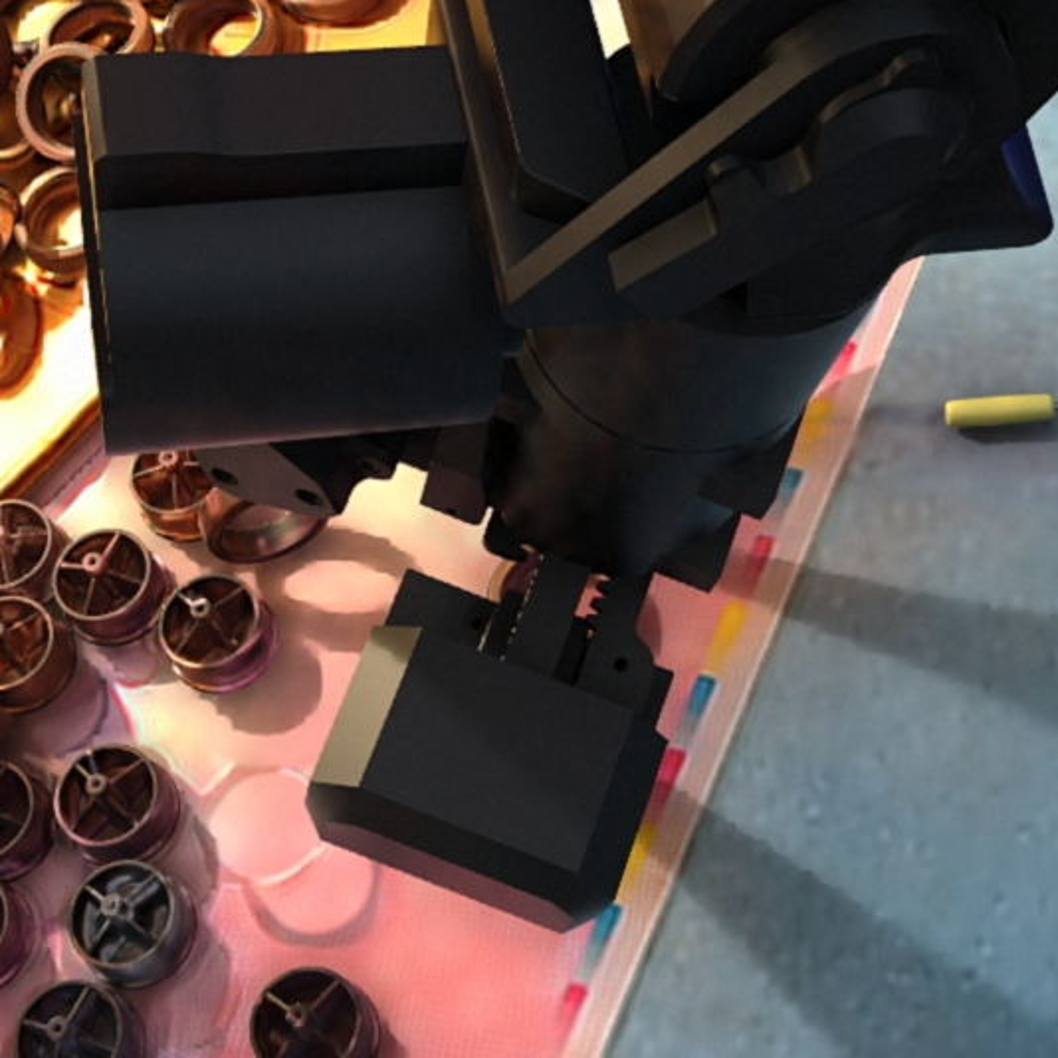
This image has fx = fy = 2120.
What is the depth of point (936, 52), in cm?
26.0
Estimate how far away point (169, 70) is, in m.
0.300
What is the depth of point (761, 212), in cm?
27.2
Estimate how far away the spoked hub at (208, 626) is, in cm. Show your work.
Real size ≈ 3.0 cm
Edge pixels: (174, 592), (259, 677)
Apparent size = sqrt((259 - 174)^2 + (677 - 592)^2) = 120 px
Distance from the camera = focal length * real size / apparent size = 2120 * 3.0 / 120 = 53.0 cm
